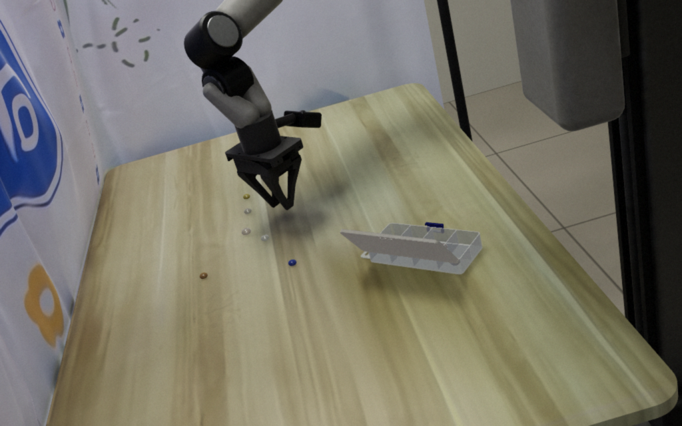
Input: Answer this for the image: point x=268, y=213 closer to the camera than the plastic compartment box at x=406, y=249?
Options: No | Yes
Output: No
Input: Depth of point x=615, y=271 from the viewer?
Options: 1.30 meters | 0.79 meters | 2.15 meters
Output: 2.15 meters
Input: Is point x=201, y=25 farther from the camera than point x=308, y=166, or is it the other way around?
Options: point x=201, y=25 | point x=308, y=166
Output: point x=308, y=166
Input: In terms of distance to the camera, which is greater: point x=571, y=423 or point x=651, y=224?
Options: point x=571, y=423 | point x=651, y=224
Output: point x=651, y=224
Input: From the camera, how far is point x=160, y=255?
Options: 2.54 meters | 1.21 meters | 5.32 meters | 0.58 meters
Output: 1.21 meters
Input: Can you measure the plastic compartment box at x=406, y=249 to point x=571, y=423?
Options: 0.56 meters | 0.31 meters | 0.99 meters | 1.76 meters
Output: 0.31 meters
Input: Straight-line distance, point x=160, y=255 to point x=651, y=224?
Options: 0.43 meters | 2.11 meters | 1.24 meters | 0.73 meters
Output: 0.73 meters
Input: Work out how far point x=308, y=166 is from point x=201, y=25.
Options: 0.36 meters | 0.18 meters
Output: 0.36 meters
